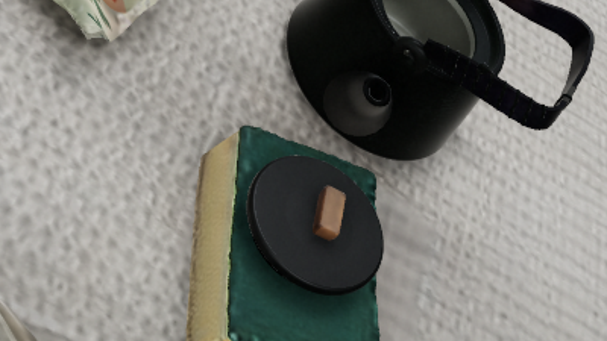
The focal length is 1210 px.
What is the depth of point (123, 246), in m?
0.45
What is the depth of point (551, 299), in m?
0.57
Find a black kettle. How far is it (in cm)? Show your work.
Pixel: (404, 31)
Endpoints: (302, 0), (552, 123)
Size in pixels = √((552 - 302)² + (123 - 0)²) = 279 px
Real size ≈ 12.8 cm
Depth = focal length × real size / size in pixels = 1210 × 12.8 / 279 = 55.5 cm
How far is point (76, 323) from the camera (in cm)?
42.0
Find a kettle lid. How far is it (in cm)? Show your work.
Pixel: (323, 220)
Endpoints: (259, 171), (370, 281)
Size in pixels = √((370 - 259)² + (281 - 171)²) = 156 px
Real size ≈ 5.9 cm
Depth = focal length × real size / size in pixels = 1210 × 5.9 / 156 = 45.8 cm
